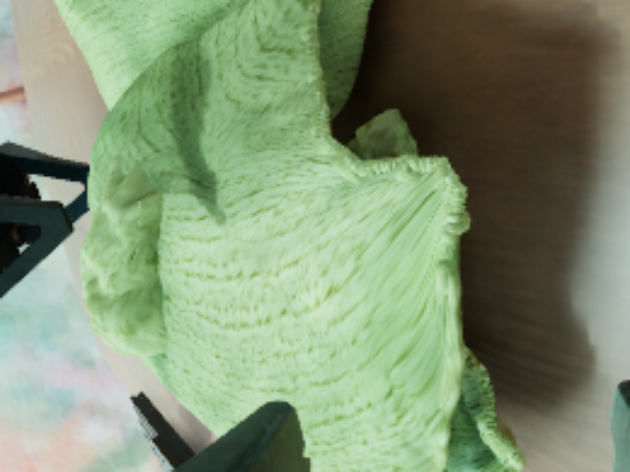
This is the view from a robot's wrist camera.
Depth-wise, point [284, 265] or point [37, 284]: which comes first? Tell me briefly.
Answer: Point [284, 265], it seems.
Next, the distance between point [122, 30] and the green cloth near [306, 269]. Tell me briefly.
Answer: The distance is about 0.124 metres.
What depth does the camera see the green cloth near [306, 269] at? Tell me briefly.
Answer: The green cloth near [306, 269] sits about 0.153 metres away.
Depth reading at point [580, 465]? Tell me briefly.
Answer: Estimated at 0.167 metres.
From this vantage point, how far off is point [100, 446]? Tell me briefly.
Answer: It's about 1.299 metres away.
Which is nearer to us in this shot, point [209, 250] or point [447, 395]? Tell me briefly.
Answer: Point [447, 395] is closest.
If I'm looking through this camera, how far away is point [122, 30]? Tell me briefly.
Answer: I'd say 0.223 metres.
